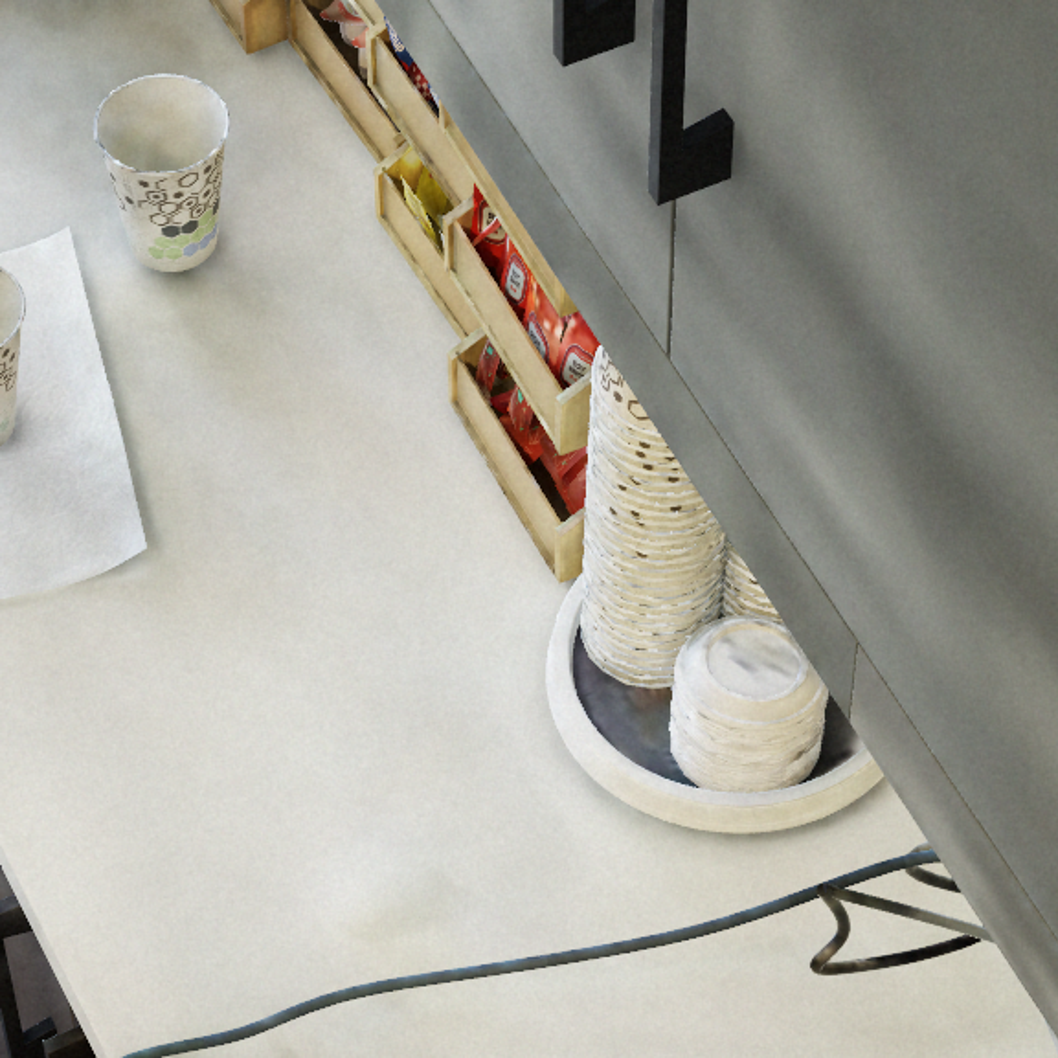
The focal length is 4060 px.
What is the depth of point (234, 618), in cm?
254.0
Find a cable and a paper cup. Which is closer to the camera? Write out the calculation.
Cable: pixel (392, 983), depth ≈ 226.9 cm
Paper cup: pixel (166, 213), depth ≈ 264.9 cm
Compare the depths: 226.9 < 264.9
Closer: cable
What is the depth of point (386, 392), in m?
2.653
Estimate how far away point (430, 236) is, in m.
2.672
